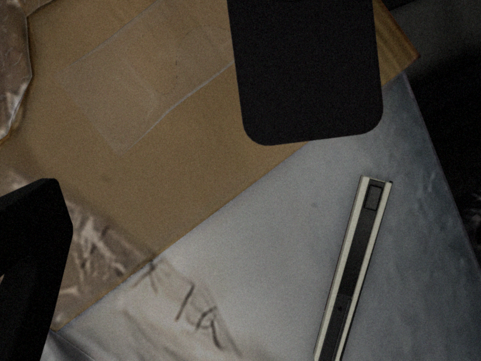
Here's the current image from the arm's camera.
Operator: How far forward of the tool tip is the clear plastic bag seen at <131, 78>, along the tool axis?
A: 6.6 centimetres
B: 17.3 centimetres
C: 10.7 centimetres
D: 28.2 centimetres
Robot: B
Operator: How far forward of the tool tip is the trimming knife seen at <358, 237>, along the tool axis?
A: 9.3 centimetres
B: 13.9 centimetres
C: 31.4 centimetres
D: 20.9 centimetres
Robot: B
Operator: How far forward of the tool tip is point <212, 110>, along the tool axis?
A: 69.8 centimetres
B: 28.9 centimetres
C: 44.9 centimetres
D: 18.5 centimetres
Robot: D
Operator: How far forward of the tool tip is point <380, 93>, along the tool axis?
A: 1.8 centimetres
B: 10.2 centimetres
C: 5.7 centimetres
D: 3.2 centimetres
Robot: C
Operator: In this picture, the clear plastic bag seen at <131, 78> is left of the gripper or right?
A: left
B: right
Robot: A
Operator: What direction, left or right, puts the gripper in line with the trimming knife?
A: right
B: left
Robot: A
